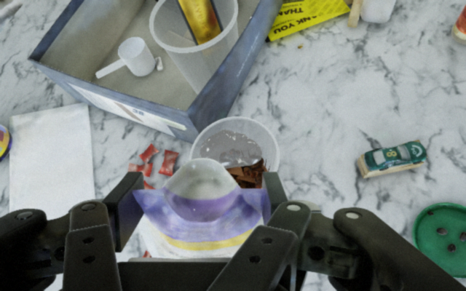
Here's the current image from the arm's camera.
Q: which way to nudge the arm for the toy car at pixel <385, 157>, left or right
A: right
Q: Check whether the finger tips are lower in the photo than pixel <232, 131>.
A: yes
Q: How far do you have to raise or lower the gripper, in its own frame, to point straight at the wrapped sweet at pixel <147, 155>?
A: down 0.084 m
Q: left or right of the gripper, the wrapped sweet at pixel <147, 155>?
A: left
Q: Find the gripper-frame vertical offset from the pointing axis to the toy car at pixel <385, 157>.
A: down 0.055 m
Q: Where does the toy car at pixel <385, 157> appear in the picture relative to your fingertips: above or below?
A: above
